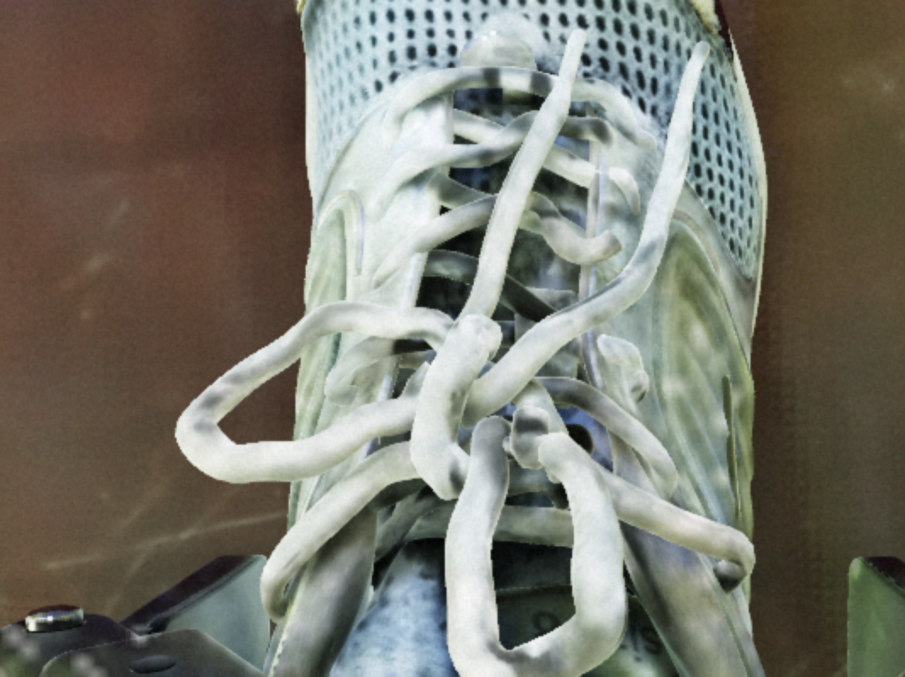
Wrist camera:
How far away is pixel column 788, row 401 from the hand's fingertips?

100 millimetres

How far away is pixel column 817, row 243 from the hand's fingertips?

121 millimetres

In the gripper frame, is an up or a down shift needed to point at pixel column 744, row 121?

up

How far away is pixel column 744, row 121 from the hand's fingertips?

106 millimetres

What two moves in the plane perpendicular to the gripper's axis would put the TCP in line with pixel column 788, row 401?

right: 60 millimetres; up: 26 millimetres

